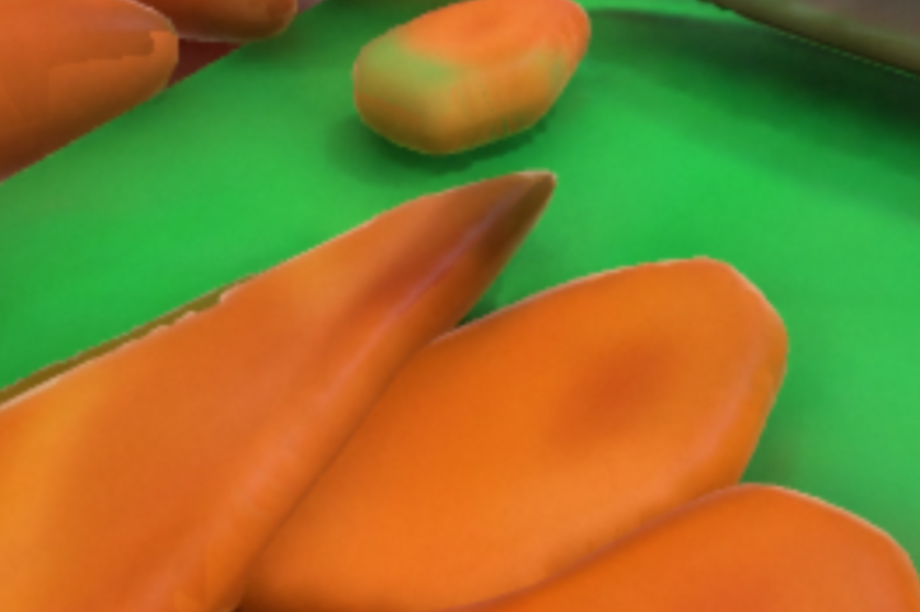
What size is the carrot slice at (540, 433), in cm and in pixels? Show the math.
Actual size ≈ 5.0 cm
Edge pixels: (251, 573), (779, 318)
Size in the image = sqrt((779 - 251)^2 + (573 - 318)^2) = 586 px
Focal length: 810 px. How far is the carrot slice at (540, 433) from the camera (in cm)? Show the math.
Depth = focal length * actual size / size in the image = 810 * 5.0 / 586 = 6.9 cm
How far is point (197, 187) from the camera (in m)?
0.11
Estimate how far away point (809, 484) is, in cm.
7.0
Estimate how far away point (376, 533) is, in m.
0.06
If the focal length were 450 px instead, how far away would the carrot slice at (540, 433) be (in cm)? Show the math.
Depth = focal length * actual size / size in the image = 450 * 5.0 / 586 = 3.8 cm
